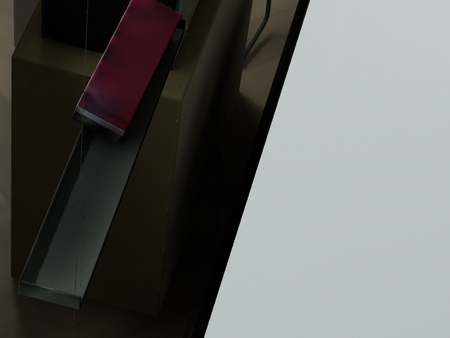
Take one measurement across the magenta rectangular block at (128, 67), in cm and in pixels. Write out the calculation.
Physical size ≈ 4.4 cm
Endpoints: (103, 54), (151, 79)
Size in the image = sqrt((151 - 103)^2 + (79 - 54)^2) = 54 px
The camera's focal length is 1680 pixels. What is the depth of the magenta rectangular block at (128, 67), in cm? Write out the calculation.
Depth = focal length * physical size / size in the image = 1680 * 4.4 / 54 = 136.9 cm
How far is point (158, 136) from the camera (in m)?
2.066
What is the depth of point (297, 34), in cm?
267.1
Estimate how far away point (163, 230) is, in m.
2.196
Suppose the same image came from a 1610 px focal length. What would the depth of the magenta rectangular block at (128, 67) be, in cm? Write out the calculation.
Depth = focal length * physical size / size in the image = 1610 * 4.4 / 54 = 131.2 cm
